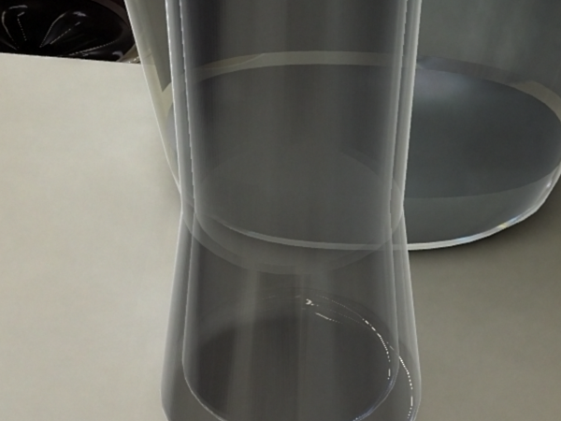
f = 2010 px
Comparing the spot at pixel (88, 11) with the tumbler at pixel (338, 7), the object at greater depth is the spot at pixel (88, 11).
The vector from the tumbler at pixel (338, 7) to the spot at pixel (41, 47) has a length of 510 mm.
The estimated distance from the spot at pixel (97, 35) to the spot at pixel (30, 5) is 35 mm.
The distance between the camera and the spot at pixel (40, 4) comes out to 783 mm.
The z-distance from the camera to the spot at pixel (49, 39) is 768 mm.
